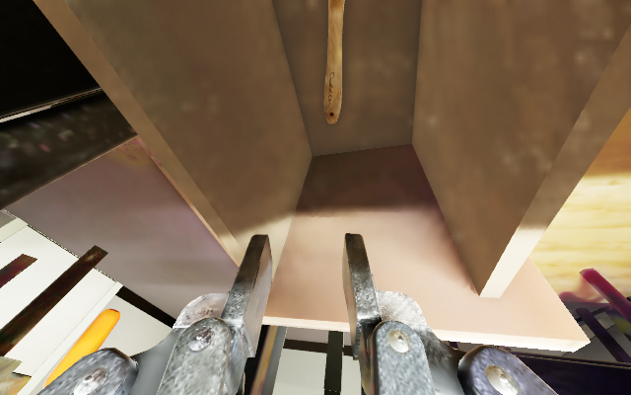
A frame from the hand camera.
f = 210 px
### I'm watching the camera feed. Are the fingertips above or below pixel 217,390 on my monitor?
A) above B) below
A

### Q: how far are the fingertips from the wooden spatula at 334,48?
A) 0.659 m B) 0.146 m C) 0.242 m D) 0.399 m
C

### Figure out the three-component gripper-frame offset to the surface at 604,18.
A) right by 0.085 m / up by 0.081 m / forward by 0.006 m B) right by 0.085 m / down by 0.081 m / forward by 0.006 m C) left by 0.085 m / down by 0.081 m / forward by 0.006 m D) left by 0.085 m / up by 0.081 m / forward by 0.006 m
A

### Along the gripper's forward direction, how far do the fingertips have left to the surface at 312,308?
0.031 m

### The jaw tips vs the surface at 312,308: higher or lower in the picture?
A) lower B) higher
B

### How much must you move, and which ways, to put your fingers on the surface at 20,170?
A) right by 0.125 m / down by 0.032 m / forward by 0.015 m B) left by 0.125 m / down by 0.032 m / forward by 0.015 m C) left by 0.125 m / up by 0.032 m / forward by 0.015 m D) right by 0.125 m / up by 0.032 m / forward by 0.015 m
C

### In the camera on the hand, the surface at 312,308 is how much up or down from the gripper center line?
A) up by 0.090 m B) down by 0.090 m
B

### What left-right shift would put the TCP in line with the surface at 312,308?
right by 0.001 m

